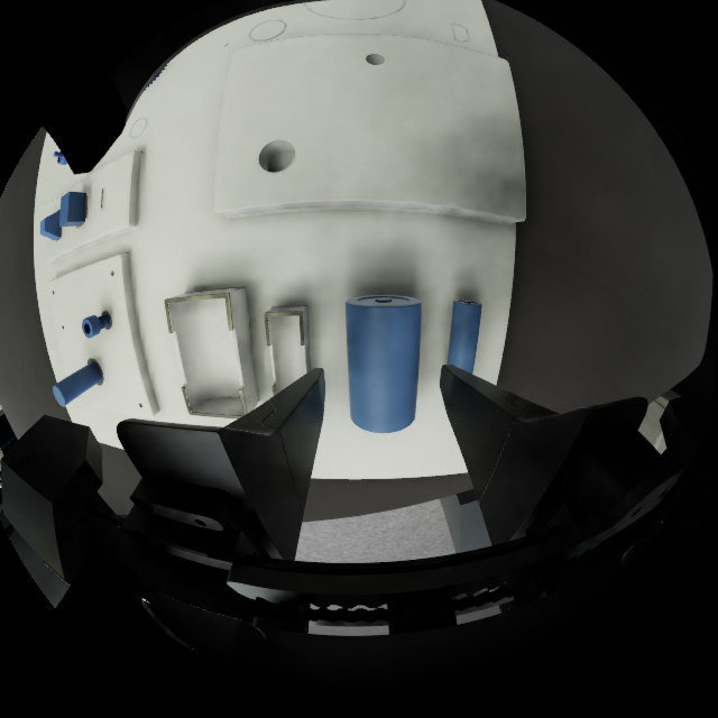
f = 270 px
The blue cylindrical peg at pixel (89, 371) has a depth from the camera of 12.3 centimeters.
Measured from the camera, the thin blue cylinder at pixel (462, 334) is 12.4 centimeters away.
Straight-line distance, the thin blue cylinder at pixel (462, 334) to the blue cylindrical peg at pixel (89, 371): 24.0 centimeters.
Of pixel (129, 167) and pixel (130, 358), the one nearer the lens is pixel (129, 167).
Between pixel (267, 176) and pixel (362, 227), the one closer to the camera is pixel (267, 176).
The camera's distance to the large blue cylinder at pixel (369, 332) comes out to 10.4 centimeters.
